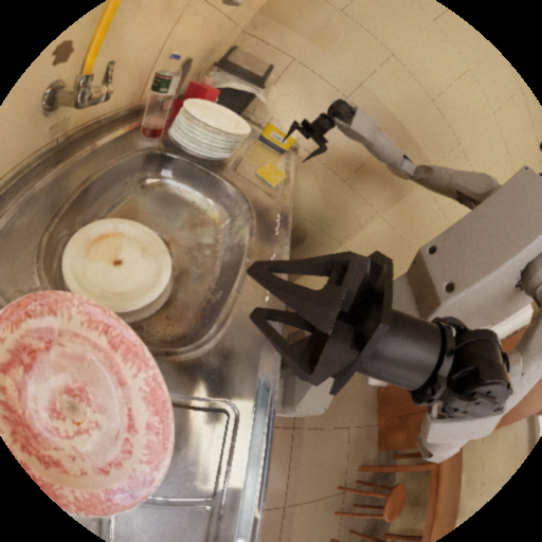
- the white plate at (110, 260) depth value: 295 millimetres
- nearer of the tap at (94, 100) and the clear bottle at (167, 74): the tap
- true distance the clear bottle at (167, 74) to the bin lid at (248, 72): 423 millimetres
